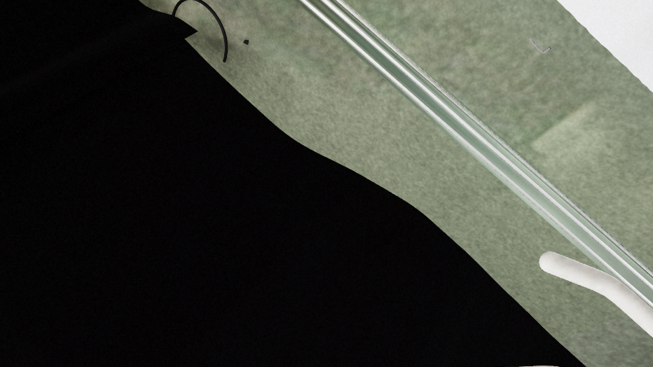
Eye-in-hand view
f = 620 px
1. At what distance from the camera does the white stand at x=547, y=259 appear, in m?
About 0.114 m
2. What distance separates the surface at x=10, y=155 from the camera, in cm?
About 130.2 cm
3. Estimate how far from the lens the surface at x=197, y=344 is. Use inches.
About 48.7 in
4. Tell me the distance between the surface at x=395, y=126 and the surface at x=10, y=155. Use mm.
About 878 mm
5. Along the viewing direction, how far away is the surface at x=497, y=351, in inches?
About 62.2 in
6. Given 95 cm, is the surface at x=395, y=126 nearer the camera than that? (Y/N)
N
